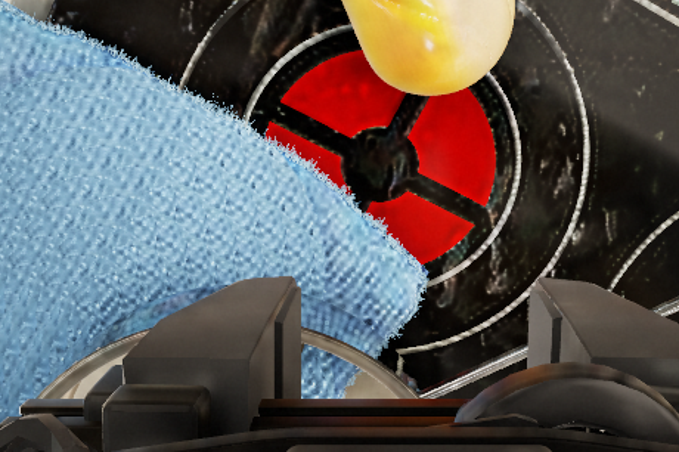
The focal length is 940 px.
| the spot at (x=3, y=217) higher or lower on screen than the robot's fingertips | Higher. |
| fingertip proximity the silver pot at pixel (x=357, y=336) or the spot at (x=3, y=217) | The silver pot at pixel (x=357, y=336). |
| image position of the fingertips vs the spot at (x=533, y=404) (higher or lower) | Higher. |
